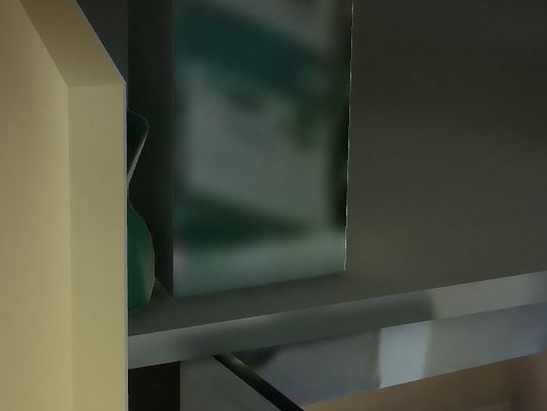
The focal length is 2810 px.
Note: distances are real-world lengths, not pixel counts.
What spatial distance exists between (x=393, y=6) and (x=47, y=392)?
0.932 metres

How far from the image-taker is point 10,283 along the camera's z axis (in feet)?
3.258

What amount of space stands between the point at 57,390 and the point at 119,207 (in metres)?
0.080

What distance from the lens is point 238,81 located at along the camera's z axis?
1391mm

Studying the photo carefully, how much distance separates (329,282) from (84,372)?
1.865ft

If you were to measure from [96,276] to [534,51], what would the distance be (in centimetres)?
92.1

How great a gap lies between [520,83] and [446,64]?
0.053m

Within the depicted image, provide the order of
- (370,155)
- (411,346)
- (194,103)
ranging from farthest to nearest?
(370,155)
(411,346)
(194,103)

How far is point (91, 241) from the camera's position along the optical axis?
0.871m

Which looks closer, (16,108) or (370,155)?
(16,108)

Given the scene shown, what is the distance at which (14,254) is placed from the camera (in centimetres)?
97.8

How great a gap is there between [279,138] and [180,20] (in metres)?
0.087

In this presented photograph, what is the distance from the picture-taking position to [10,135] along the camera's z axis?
3.159 ft

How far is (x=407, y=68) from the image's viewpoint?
1.733 meters

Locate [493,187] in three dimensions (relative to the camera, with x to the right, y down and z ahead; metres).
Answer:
(0.122, -0.010, 1.565)

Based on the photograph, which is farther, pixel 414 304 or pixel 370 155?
pixel 370 155

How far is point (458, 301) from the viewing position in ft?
4.769

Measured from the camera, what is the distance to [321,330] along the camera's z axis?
56.27 inches

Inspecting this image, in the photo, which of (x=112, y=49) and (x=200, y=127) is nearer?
(x=200, y=127)

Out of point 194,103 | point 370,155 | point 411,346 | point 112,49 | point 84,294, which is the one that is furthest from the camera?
point 112,49

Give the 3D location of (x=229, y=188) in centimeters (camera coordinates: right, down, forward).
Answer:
(-2.2, -0.8, 141.2)

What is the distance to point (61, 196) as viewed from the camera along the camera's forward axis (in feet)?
2.876

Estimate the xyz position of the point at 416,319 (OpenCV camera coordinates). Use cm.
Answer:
(7.4, 5.9, 144.8)
